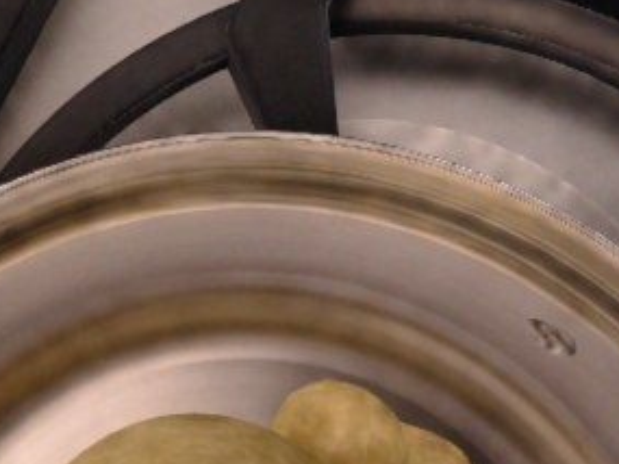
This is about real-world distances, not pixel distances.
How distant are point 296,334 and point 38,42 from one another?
5.7 cm

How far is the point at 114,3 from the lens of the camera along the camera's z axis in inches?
6.59

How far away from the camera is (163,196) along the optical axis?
112 millimetres

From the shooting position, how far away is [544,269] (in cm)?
11.2

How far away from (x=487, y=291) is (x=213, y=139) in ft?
0.100

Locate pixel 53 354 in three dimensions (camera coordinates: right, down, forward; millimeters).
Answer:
(-26, 13, 132)

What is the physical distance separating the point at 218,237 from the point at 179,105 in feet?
0.149

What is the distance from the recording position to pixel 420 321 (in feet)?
0.440

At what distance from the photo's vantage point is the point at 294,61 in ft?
0.473

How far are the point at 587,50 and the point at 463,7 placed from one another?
0.049ft

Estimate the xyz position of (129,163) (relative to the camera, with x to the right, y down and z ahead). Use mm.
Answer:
(-15, -6, 109)

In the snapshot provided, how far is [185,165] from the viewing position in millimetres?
111

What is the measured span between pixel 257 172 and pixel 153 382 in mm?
32

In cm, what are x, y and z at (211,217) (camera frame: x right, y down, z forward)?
(-0.9, -0.1, 11.7)

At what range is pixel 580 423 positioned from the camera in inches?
5.17

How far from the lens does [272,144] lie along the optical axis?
0.109 metres

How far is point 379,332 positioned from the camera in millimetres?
135
